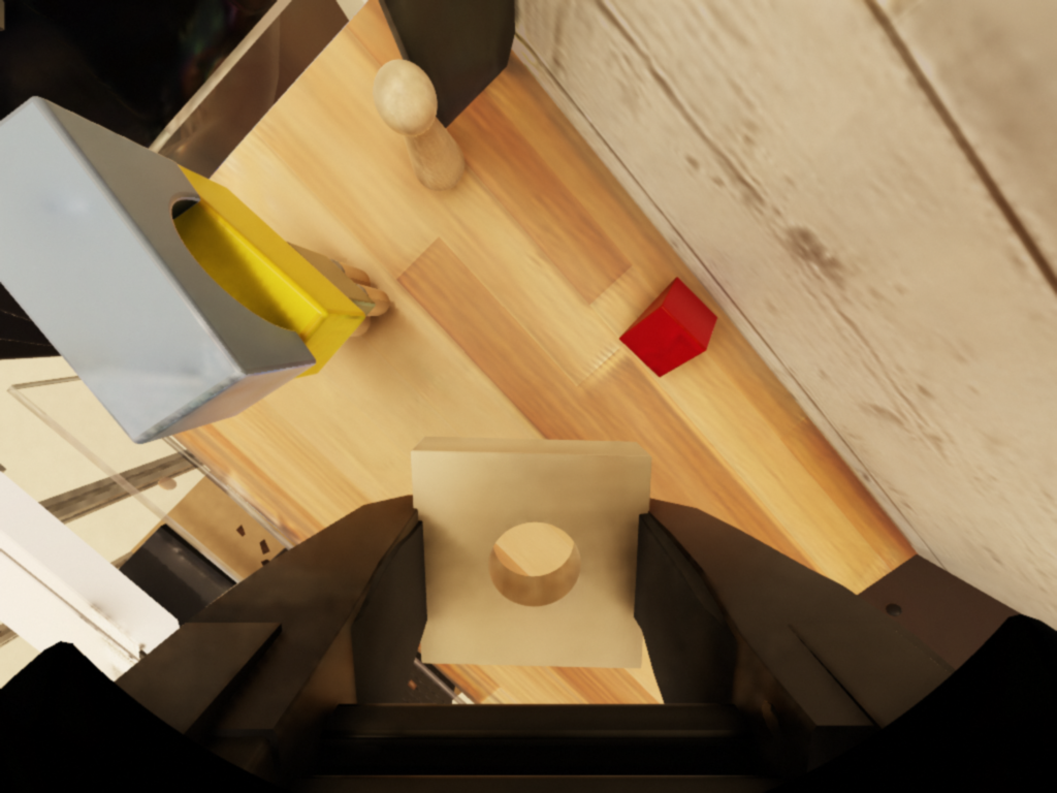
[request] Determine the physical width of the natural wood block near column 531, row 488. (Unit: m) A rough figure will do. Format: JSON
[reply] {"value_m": 0.04}
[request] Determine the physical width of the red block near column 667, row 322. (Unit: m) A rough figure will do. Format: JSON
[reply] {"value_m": 0.04}
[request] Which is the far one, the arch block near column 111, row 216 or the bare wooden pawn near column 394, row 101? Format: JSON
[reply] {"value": "bare wooden pawn"}
